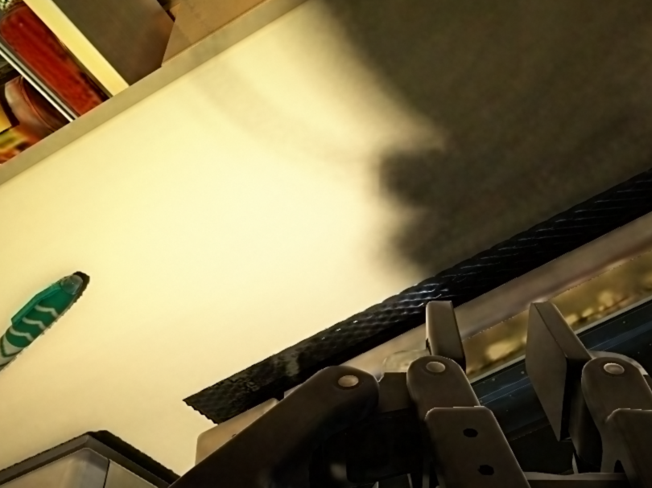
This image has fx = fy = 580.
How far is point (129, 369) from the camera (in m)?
0.405
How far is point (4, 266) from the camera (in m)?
0.334
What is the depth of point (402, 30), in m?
0.289
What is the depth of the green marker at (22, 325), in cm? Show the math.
True span ≈ 1.9 cm
Edges: (13, 316), (35, 339)
Span in the image = √((35 - 13)² + (339 - 316)²) = 32 px
Depth = focal length · true span / span in the image = 580 · 1.9 / 32 = 34.4 cm
